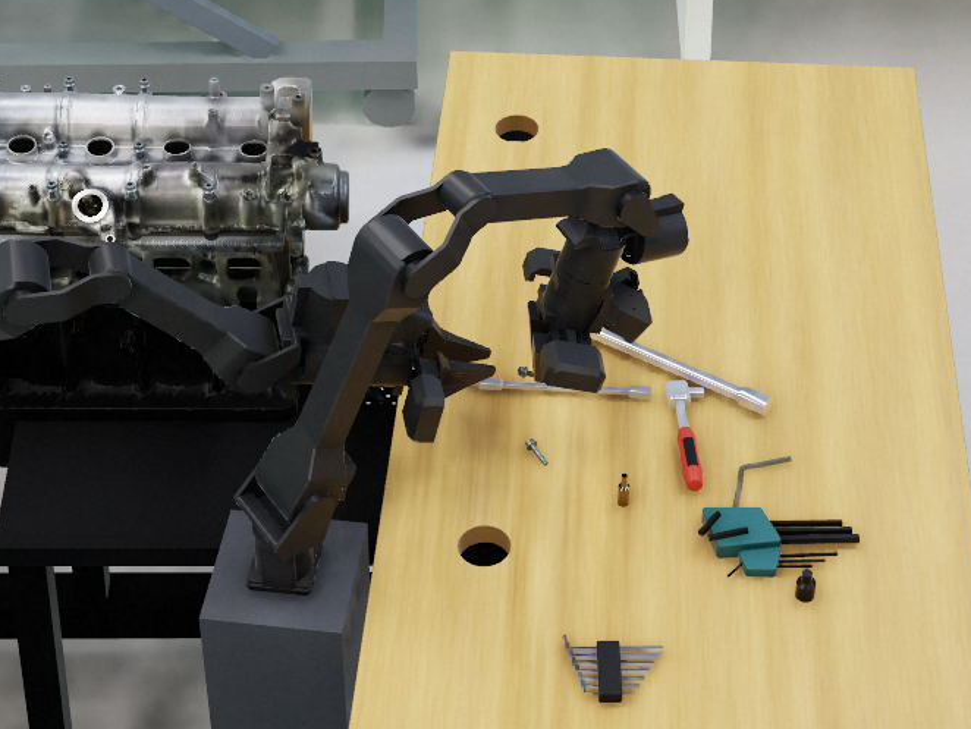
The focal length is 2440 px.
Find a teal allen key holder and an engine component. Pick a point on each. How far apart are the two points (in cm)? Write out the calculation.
Teal allen key holder: pixel (738, 528), depth ≈ 242.7 cm
Engine component: pixel (255, 185), depth ≈ 257.3 cm
Offset in the image plane ≈ 59.9 cm
Depth offset = 257.3 - 242.7 = 14.6 cm
Total distance = √(offset in the image plane² + depth offset²) = √(59.9² + 14.6²) = 61.7 cm
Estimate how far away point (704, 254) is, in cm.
278.6
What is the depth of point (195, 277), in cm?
261.9
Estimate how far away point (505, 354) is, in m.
2.653
